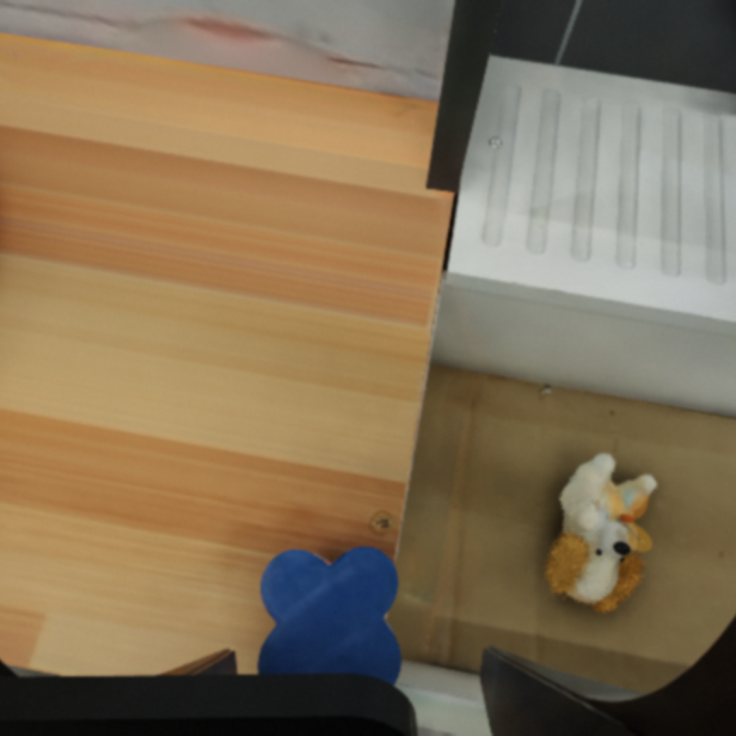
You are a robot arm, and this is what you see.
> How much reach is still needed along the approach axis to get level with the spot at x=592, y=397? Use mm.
The approach-axis offset between the TCP and the spot at x=592, y=397 is 180 mm.
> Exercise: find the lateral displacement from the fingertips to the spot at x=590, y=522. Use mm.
The lateral shift required before the jaws line up with the spot at x=590, y=522 is 99 mm to the right.
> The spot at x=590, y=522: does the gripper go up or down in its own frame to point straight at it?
For pointing at the spot at x=590, y=522, the required vertical shift in the end effector's frame is down.
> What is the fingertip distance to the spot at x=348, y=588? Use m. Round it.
The distance from the fingertips to the spot at x=348, y=588 is 0.02 m.
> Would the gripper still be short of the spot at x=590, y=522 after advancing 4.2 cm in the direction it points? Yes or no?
Yes
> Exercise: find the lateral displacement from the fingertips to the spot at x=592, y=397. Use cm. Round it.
The arm's lateral step to align the jaws with the spot at x=592, y=397 is 13 cm to the right.
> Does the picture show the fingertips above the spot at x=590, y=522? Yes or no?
No.
